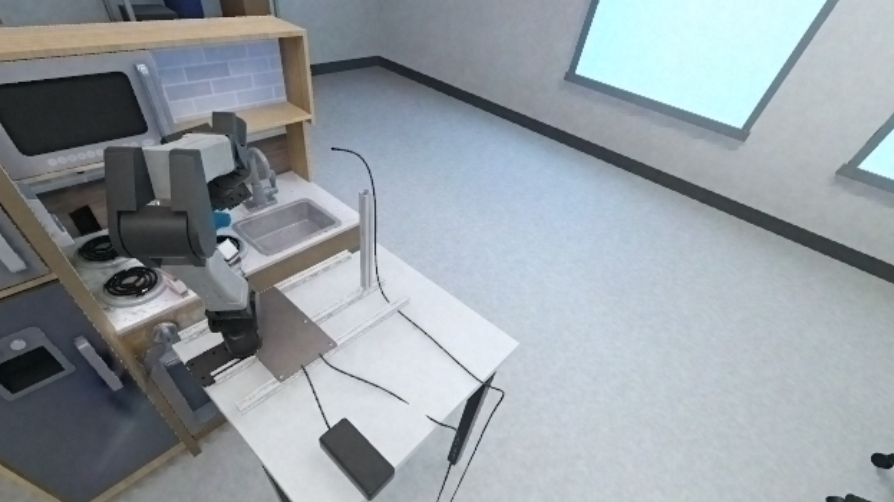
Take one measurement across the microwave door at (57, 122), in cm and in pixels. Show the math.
Actual size ≈ 20.6 cm
Opposite edges: (52, 55), (61, 169)
Size in pixels = √((61 - 52)² + (169 - 55)²) = 114 px
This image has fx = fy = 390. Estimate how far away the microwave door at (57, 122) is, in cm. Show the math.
Distance = focal length × actual size / size in pixels = 390 × 20.6 / 114 = 70.5 cm
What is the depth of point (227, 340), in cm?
71.0
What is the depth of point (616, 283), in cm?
211.5
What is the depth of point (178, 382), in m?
1.034
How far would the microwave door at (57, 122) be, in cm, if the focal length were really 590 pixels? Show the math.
Distance = focal length × actual size / size in pixels = 590 × 20.6 / 114 = 106.6 cm
